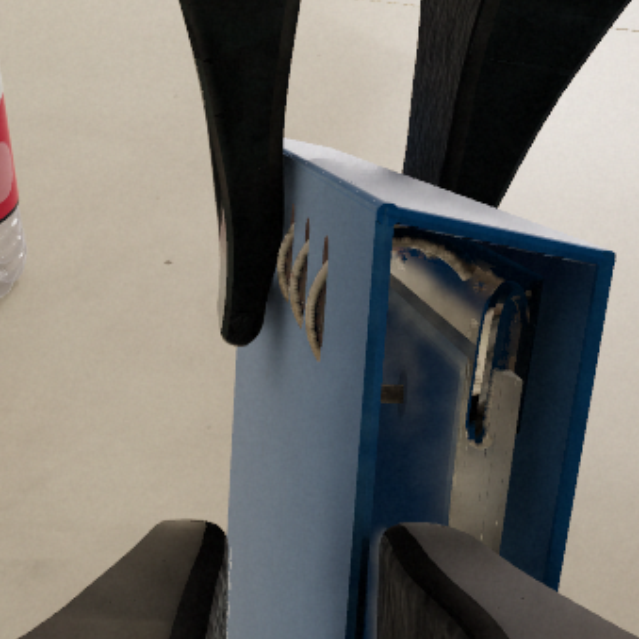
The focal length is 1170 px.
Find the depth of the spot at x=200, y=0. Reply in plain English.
From the lens, the spot at x=200, y=0 is about 16.0 cm away.

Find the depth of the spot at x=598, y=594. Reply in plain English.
From the lens, the spot at x=598, y=594 is about 37.5 cm away.

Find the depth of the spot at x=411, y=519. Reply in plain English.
From the lens, the spot at x=411, y=519 is about 12.5 cm away.

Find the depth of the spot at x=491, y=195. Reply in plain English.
From the lens, the spot at x=491, y=195 is about 17.8 cm away.

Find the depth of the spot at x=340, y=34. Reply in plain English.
From the lens, the spot at x=340, y=34 is about 76.7 cm away.

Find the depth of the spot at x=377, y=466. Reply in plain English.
From the lens, the spot at x=377, y=466 is about 14.6 cm away.

